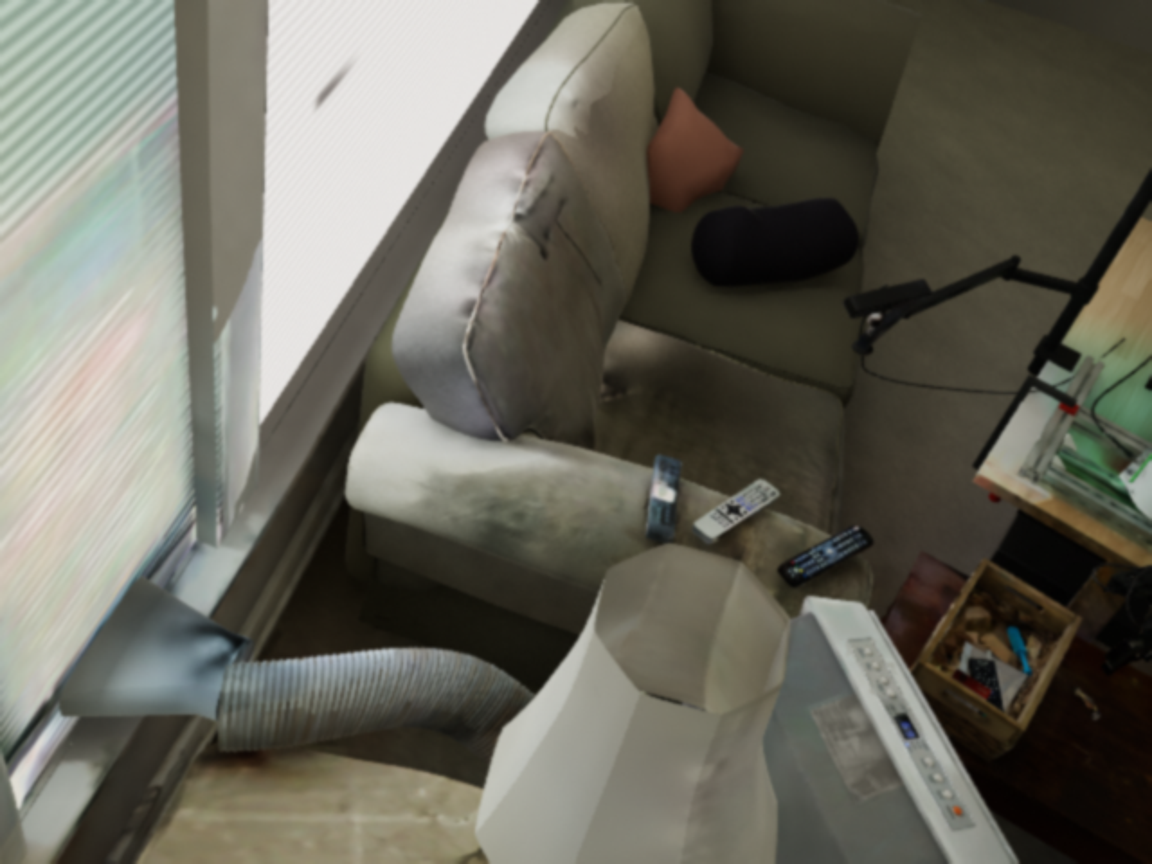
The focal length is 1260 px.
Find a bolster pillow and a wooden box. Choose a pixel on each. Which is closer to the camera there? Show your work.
Bolster pillow: pixel (821, 233), depth ~ 303.7 cm
Wooden box: pixel (1034, 621), depth ~ 227.3 cm
Compare the depths: 227.3 < 303.7
Answer: wooden box
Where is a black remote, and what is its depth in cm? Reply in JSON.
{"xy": [852, 537], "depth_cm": 218.1}
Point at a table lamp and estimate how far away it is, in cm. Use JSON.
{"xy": [674, 600], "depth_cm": 135.2}
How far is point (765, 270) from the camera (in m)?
2.992
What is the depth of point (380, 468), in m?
2.159
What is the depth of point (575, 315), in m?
2.483
